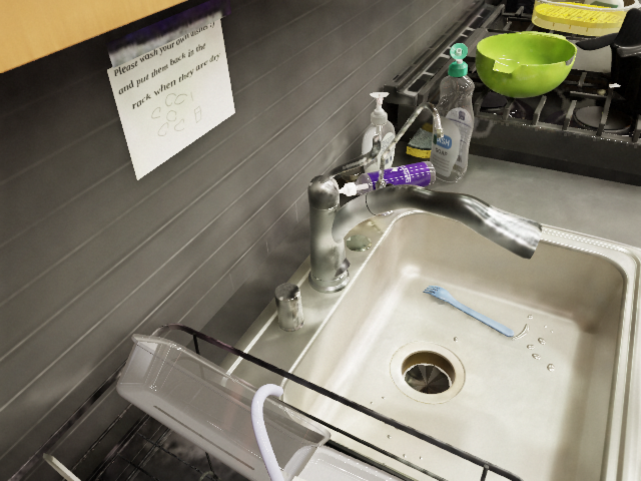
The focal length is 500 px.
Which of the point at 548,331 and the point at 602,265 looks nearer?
the point at 602,265

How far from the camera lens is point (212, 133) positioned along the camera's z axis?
0.635m

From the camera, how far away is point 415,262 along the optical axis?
3.203 ft

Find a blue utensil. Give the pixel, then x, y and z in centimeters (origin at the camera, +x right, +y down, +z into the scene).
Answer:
(497, 326), at (30.1, 14.6, 85.7)

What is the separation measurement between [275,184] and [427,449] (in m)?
0.451

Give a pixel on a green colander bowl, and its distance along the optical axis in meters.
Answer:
[536, 68], 0.918 meters

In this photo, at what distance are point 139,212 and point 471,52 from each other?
99.4cm

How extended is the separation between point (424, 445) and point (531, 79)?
2.212ft

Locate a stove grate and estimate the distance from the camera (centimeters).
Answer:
(475,110), 101.2 centimeters

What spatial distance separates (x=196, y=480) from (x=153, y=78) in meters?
0.426

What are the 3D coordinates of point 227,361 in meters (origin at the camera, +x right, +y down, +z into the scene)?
(-0.124, 0.161, 0.673)

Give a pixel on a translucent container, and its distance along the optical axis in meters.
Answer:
(180,389), 0.441 meters

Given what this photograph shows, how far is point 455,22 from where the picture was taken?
1386 millimetres

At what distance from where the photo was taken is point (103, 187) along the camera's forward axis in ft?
1.666

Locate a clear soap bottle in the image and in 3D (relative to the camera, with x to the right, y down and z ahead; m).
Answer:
(453, 155), at (0.248, -0.158, 0.941)

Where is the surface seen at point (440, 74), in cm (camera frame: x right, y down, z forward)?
(26.8, -37.1, 112.6)

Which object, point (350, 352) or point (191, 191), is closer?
point (191, 191)

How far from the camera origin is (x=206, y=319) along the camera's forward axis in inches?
28.79

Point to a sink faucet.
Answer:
(501, 226)

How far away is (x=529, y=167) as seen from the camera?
1.008 meters

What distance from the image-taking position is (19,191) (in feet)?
1.413

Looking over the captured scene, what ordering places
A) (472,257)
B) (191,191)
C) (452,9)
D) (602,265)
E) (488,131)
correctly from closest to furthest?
1. (191,191)
2. (602,265)
3. (472,257)
4. (488,131)
5. (452,9)

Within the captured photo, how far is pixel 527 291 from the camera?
894mm
